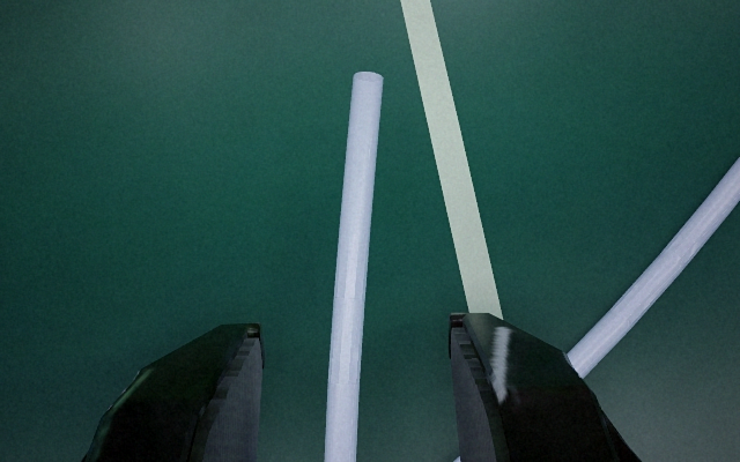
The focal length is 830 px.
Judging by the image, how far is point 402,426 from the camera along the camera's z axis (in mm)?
117

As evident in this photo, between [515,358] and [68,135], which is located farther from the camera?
[68,135]

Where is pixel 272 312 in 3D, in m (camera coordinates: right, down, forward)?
(-0.014, 0.012, 0.122)

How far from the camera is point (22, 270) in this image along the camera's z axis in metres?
0.126

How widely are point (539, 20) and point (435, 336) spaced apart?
53 millimetres

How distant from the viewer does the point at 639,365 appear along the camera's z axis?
0.384 feet

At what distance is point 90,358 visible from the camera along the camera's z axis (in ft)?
0.400

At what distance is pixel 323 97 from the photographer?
5.12 inches

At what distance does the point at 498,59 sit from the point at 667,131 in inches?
1.09

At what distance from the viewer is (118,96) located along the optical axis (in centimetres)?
13.2

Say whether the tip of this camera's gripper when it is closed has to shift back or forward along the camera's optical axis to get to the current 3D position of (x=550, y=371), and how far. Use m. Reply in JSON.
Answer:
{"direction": "back", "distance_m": 0.028}

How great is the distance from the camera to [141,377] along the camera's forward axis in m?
0.073

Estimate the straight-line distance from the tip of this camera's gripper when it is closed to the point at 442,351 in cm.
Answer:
2.6

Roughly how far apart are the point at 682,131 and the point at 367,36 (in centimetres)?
5.1

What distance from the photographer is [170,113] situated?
0.131m

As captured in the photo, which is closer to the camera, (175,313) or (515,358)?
(515,358)

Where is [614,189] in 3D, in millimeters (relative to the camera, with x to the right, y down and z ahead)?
(36, -6, 123)

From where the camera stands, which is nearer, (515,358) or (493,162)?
(515,358)

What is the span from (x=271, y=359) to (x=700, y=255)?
6.4 cm

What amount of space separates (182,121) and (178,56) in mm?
11

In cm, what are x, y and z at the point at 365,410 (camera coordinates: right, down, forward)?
(-0.1, 2.6, 11.8)

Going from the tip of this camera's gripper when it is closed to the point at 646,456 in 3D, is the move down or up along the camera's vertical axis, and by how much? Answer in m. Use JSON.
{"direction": "down", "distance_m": 0.018}

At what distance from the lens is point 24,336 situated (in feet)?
0.405

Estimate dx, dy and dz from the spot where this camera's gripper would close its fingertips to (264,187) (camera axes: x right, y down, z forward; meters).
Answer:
(-0.015, -0.020, 0.031)
